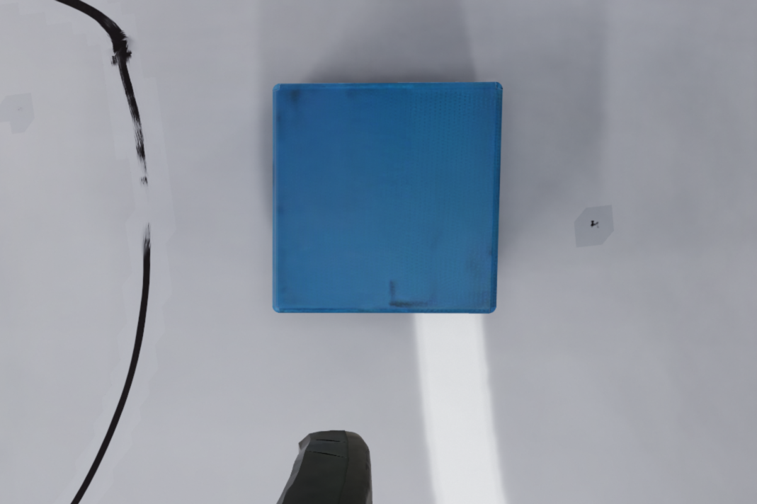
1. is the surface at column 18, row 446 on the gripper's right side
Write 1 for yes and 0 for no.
0
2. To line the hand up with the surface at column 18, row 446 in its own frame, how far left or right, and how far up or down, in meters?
Shift 0.125 meters left and 0.088 meters down.
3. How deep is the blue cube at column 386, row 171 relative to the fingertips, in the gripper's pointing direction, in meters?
0.118 meters or so.
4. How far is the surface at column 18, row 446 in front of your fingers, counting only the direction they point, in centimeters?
Around 15.2 centimeters forward.
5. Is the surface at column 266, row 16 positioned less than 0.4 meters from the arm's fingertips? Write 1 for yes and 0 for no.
1
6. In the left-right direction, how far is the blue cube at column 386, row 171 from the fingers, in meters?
Best guess: 0.029 meters left.
